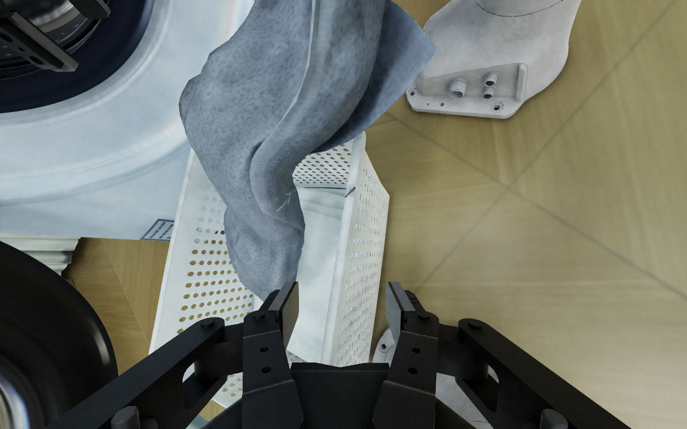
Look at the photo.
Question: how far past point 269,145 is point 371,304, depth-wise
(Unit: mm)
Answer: 213

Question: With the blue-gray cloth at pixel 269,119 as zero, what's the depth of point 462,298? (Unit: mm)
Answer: 218

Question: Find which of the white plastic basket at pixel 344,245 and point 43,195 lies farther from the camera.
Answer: point 43,195

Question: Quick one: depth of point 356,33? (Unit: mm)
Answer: 135

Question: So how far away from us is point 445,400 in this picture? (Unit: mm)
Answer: 266

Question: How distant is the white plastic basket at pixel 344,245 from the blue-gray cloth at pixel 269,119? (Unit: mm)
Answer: 122

